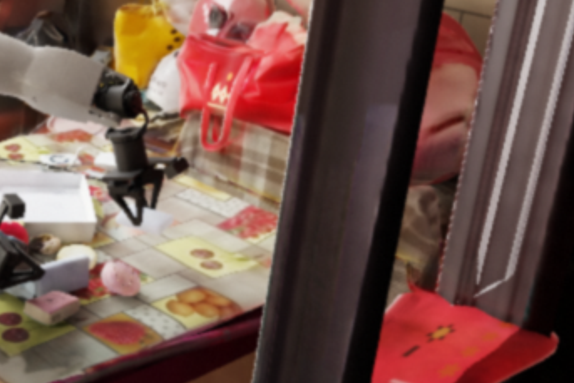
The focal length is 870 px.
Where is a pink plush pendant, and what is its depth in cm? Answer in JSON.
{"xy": [121, 278], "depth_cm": 139.8}
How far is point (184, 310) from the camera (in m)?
1.39
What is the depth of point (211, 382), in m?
2.24
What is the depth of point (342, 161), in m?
1.08
